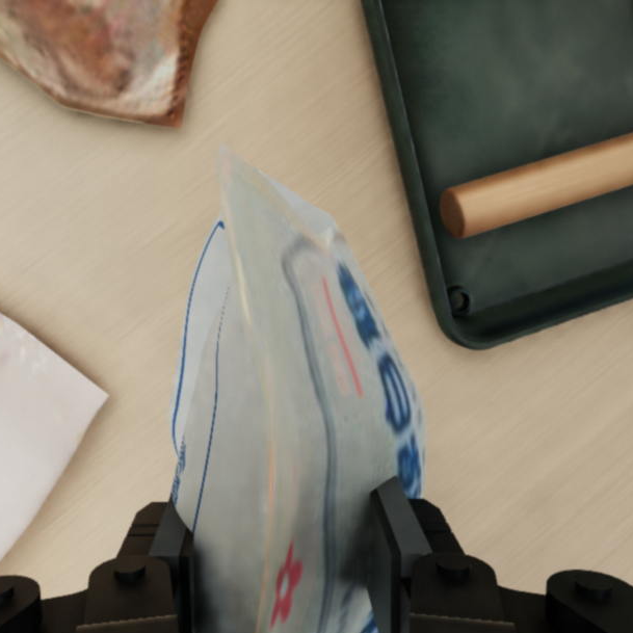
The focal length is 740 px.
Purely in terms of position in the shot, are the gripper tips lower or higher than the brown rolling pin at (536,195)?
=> lower
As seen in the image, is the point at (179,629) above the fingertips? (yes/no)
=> no
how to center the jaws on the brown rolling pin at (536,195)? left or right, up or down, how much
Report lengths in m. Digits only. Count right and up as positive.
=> (+0.112, +0.068)
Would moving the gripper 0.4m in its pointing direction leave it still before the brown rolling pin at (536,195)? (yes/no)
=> no
